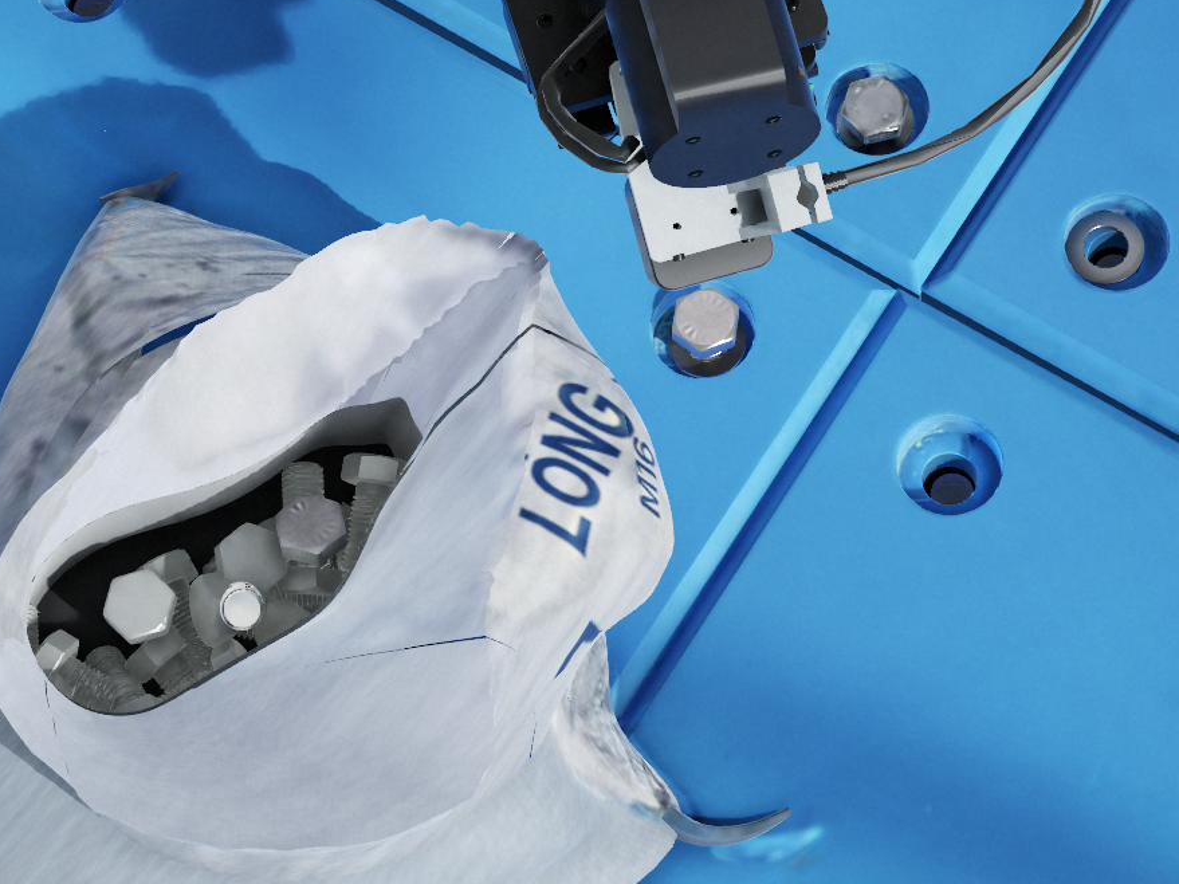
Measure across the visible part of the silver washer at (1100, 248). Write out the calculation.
Actual size ~ 3.0 cm
Edges: (1066, 248), (1143, 248)
Size in the image = 1143 - 1066 = 77 px
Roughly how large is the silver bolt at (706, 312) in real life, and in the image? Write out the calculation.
Actual size ~ 2.8 cm
Edges: (699, 359), (710, 287)
Size in the image = sqrt((710 - 699)**2 + (359 - 287)**2) = 73 px
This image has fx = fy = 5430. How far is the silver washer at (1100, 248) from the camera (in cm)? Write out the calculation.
Depth = focal length * actual size / size in the image = 5430 * 3.0 / 77 = 211.6 cm
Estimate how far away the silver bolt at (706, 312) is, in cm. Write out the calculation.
Depth = focal length * actual size / size in the image = 5430 * 2.8 / 73 = 208.3 cm
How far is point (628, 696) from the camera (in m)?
2.03
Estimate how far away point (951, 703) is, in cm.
201.0
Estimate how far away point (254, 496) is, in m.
2.00
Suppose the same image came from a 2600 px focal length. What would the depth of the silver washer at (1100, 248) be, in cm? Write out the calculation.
Depth = focal length * actual size / size in the image = 2600 * 3.0 / 77 = 101.3 cm
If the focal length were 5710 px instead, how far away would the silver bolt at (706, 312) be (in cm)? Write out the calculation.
Depth = focal length * actual size / size in the image = 5710 * 2.8 / 73 = 219.0 cm
